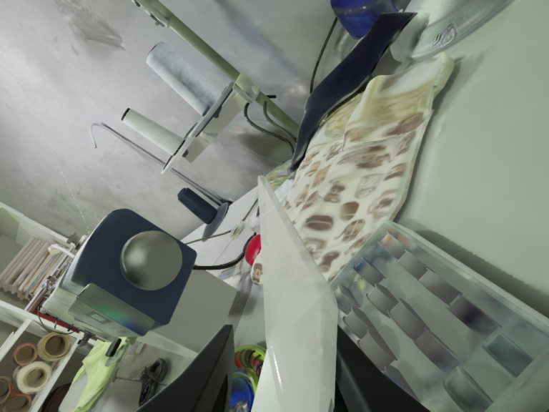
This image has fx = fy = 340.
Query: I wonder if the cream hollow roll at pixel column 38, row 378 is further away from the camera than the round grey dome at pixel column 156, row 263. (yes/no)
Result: Yes.
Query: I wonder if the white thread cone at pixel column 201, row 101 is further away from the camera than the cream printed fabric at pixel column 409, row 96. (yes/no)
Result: Yes.
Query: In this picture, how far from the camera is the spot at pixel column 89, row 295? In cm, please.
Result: 35.0 cm.
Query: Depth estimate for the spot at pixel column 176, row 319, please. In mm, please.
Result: 459 mm.
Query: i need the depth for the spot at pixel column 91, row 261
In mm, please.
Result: 365 mm.
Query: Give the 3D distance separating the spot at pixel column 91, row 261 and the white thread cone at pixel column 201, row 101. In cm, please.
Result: 29.0 cm.
